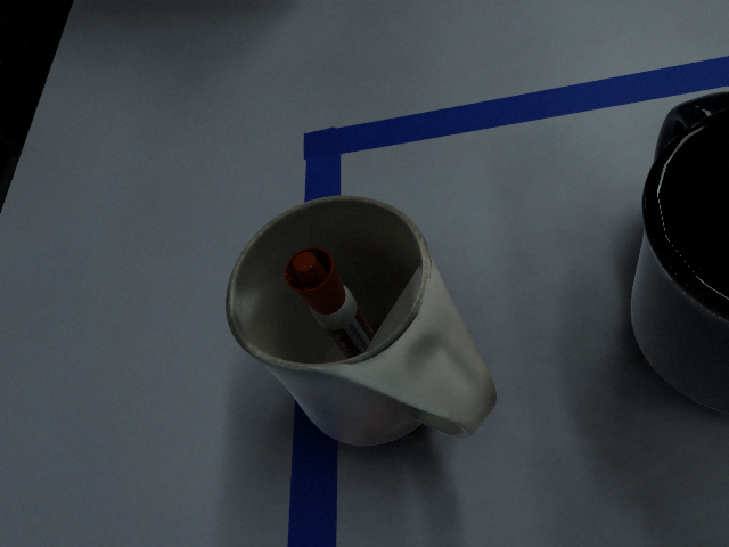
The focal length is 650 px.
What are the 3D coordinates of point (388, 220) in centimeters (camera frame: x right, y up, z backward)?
(1.0, 2.2, -26.6)

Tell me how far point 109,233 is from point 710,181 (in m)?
0.359

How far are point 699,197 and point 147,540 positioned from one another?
0.307m

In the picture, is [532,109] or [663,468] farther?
[532,109]

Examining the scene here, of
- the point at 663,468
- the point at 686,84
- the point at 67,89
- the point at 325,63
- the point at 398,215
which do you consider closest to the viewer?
the point at 398,215

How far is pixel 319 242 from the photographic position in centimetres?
29.0

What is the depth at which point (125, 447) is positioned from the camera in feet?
1.156

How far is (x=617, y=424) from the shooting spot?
29.6cm

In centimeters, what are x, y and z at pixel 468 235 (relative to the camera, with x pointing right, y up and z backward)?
(5.9, 2.2, -36.8)

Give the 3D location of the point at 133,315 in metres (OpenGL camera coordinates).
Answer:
(-0.141, -0.025, -0.398)

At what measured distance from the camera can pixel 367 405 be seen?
0.869 feet

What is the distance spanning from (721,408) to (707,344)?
54mm

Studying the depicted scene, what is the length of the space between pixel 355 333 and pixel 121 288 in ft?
0.685

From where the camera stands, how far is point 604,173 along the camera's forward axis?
36.7cm

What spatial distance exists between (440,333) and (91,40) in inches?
18.82

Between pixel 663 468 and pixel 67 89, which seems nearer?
pixel 663 468

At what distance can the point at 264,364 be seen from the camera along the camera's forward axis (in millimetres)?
241

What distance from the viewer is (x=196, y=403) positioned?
1.165ft

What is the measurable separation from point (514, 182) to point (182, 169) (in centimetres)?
22.8

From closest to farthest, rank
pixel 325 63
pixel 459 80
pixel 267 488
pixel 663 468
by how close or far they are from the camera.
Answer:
pixel 663 468
pixel 267 488
pixel 459 80
pixel 325 63

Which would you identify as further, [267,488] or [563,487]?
[267,488]

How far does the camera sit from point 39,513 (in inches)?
13.57

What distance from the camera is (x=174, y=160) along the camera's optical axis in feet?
1.511
